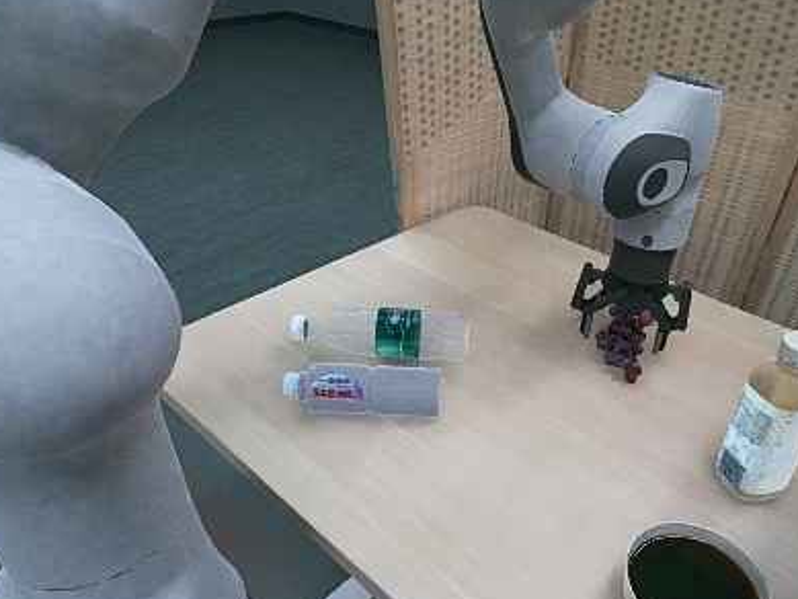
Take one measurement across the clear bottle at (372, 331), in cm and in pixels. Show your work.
Physical span ≈ 20.9 cm
Edge pixels: (303, 327), (467, 337)
Span in pixels = √((467 − 303)² + (337 − 327)²) = 164 px
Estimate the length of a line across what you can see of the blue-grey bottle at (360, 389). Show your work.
Physical span ≈ 16.3 cm
Edge pixels: (297, 386), (441, 393)
Span in pixels = √((441 − 297)² + (393 − 386)²) = 144 px
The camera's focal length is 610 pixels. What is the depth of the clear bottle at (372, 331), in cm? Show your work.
Depth = focal length × physical span ÷ span in pixels = 610 × 20.9 ÷ 164 = 77.7 cm
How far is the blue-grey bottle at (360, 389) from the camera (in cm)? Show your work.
Depth = focal length × physical span ÷ span in pixels = 610 × 16.3 ÷ 144 = 69.0 cm
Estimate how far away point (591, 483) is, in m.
0.649
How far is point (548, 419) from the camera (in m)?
0.724
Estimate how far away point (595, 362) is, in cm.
81.7
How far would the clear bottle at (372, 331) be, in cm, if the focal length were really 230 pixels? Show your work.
Depth = focal length × physical span ÷ span in pixels = 230 × 20.9 ÷ 164 = 29.3 cm
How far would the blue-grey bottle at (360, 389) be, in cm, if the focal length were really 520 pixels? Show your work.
Depth = focal length × physical span ÷ span in pixels = 520 × 16.3 ÷ 144 = 58.9 cm
